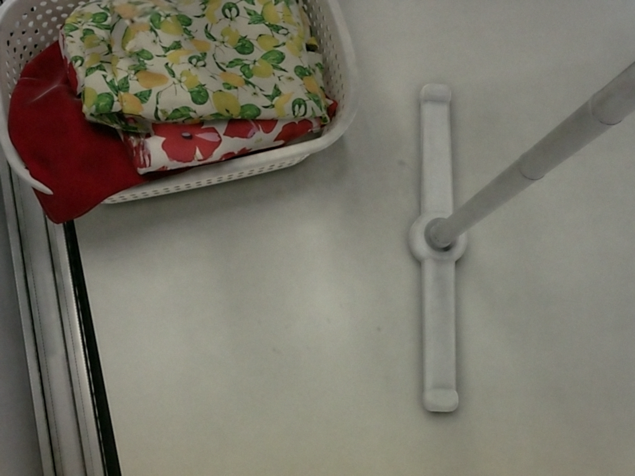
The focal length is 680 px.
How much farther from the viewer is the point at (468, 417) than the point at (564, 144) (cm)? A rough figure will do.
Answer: 26 cm.
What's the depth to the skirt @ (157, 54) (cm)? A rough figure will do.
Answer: 65 cm.
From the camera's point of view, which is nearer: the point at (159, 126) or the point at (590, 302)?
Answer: The point at (159, 126).
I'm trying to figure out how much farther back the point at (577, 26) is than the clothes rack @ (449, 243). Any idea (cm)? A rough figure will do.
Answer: 13 cm.
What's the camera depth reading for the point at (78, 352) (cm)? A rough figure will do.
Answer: 73 cm.
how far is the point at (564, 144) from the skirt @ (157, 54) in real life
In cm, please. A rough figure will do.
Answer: 39 cm.
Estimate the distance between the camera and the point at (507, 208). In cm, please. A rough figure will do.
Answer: 77 cm.
